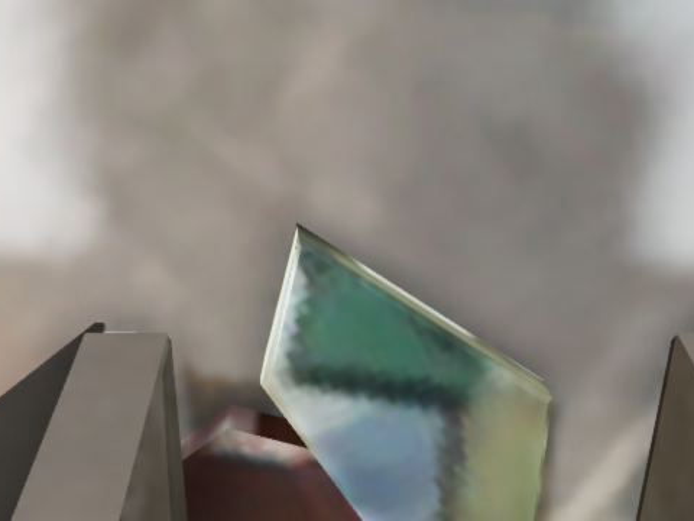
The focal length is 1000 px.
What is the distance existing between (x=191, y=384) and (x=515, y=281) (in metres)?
0.03

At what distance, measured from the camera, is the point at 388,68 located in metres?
0.07

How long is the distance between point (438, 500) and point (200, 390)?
2.3 cm

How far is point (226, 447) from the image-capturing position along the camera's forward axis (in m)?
0.09

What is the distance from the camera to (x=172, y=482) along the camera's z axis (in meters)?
0.07

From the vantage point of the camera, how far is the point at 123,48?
0.237 feet

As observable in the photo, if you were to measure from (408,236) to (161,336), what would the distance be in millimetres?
21

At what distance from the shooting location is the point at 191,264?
0.271ft

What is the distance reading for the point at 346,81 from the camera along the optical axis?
7.3 centimetres

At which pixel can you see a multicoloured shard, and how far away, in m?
(334, 350), 0.080 m

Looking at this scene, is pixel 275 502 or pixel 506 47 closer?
pixel 506 47

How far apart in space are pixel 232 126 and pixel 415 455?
32mm

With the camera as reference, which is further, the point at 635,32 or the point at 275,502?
the point at 275,502

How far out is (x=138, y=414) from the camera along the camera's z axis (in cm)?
6.4

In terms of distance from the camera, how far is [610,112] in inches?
2.88

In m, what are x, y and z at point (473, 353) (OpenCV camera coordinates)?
(0.010, 0.008, 0.082)

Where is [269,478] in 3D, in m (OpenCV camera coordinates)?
(-0.007, 0.019, 0.089)
